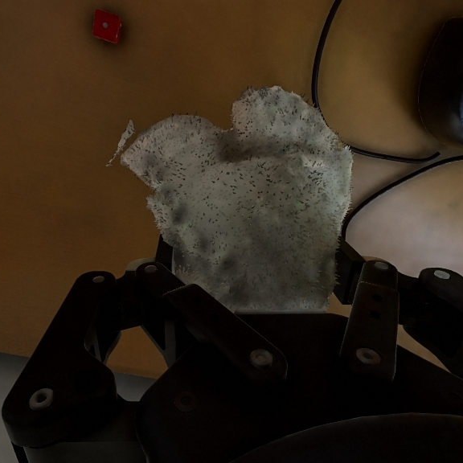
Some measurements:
[request] need width of the small red die
[reply] 0.018 metres.
[request] What depth does the camera see the small red die at?
[reply] 0.194 metres.
